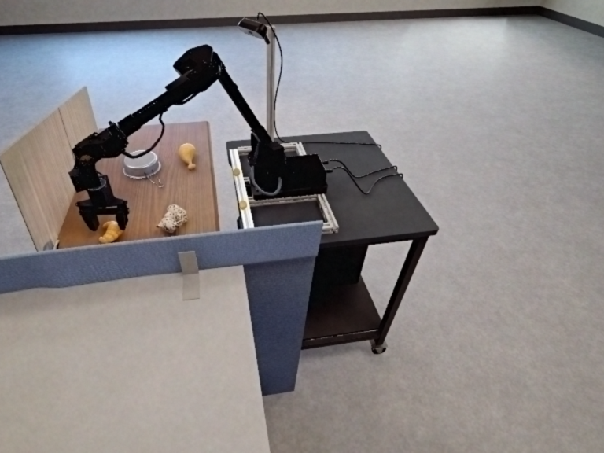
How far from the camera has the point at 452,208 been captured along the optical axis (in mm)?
2057

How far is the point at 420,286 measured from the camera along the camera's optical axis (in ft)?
5.364

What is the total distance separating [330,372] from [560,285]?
113.2 cm

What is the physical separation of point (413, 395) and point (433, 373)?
0.126 m

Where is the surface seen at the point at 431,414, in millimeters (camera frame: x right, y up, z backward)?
(421, -619, -1239)

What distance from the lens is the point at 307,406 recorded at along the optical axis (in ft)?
3.989

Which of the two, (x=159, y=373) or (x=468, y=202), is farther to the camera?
(x=468, y=202)

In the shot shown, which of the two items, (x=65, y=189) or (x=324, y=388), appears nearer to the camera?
(x=65, y=189)

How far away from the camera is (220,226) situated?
5.978 feet

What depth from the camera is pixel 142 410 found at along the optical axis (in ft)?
1.598

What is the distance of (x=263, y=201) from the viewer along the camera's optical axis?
3.091 ft

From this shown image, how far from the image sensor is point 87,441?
452 millimetres

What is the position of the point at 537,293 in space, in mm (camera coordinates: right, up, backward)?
(1002, -288, -1658)

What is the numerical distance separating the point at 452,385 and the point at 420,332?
0.214 m

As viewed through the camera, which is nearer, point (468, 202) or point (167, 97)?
point (167, 97)

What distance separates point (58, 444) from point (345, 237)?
2.179ft

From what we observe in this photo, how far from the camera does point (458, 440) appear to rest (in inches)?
46.80
